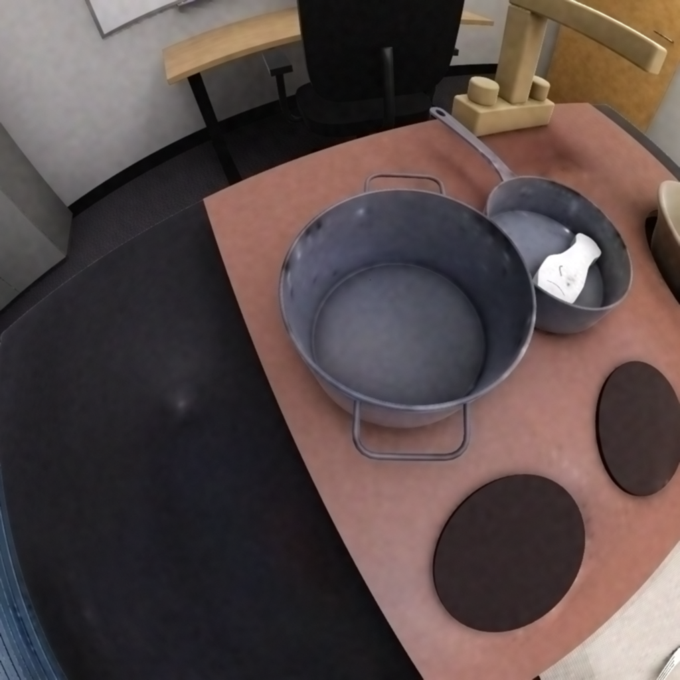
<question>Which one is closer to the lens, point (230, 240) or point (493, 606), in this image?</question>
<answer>Point (493, 606).</answer>
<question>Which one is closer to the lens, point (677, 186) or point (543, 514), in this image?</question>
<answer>Point (543, 514).</answer>
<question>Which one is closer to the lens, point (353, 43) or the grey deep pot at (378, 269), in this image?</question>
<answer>The grey deep pot at (378, 269).</answer>
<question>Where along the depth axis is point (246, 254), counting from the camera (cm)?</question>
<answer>24.6cm.</answer>
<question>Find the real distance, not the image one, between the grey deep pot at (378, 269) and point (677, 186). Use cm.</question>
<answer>37.2cm.</answer>
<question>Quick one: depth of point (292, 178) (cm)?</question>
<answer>27.9cm.</answer>
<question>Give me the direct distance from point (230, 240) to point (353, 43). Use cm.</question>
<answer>83.6cm.</answer>
